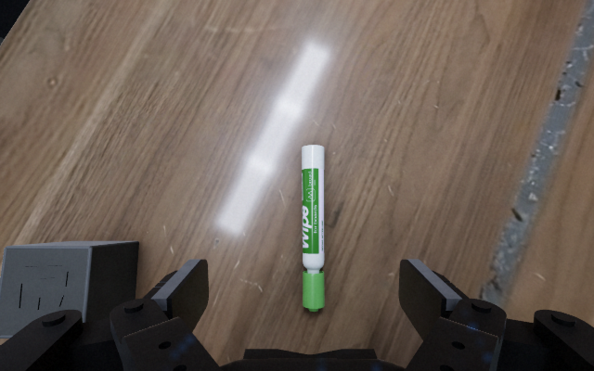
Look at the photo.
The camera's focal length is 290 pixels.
Input: Which is closest to the pincers, the green marker cap or the surface at <549, 139>?
Output: green marker cap
Input: Give me the range from the camera to the surface at <207, 134>. I need it in cm. Leave out the unit.
Output: 24.6
Input: Does the TCP fall short of the surface at <113, 58> after 20 centimetres along its heading? Reply YES or NO.
Output: NO
Input: Vertically, in the tool's frame, how far is it from the tool tip's line to the surface at <207, 134> in cm? Leave out the unit. Use signs: + is down.
Output: -7.0
Input: In the wrist camera image, what side-to-side and up-down translation aligns the tool tip with the surface at <113, 58> in cm? Leave out the unit. Count right and down as positive.
Output: (-16.2, -13.5)
Input: Where's the surface at <207, 134> relative to the claw, left or right?
Output: left
